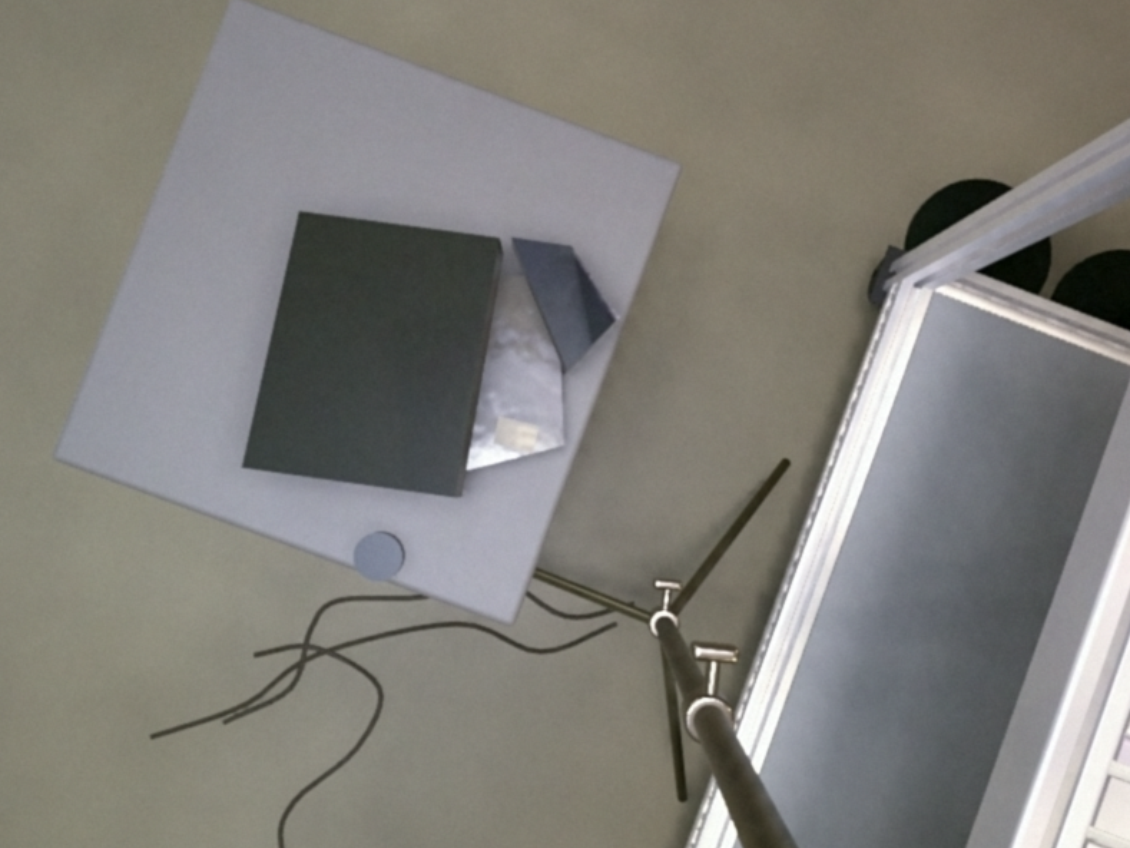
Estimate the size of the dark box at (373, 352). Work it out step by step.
Actual span ≈ 22.6 cm
Edges: (351, 482), (396, 223)
Span in the image = √((396 - 351)² + (482 - 223)²) = 263 px
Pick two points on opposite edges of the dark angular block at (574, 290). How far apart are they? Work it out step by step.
Actual span ≈ 5.6 cm
Edges: (537, 306), (595, 282)
Span in the image = √((595 - 537)² + (306 - 282)²) = 63 px
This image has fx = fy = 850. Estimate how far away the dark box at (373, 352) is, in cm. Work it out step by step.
Depth = focal length × actual span / span in the image = 850 × 22.6 / 263 = 73.0 cm
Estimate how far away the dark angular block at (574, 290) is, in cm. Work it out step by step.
Depth = focal length × actual span / span in the image = 850 × 5.6 / 63 = 75.6 cm
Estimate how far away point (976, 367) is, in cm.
101.3
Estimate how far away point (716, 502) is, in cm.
115.0
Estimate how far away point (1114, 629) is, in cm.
49.2
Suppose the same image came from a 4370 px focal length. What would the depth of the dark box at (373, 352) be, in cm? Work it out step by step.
Depth = focal length × actual span / span in the image = 4370 × 22.6 / 263 = 375.5 cm
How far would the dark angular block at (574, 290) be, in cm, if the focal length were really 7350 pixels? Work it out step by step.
Depth = focal length × actual span / span in the image = 7350 × 5.6 / 63 = 653.3 cm
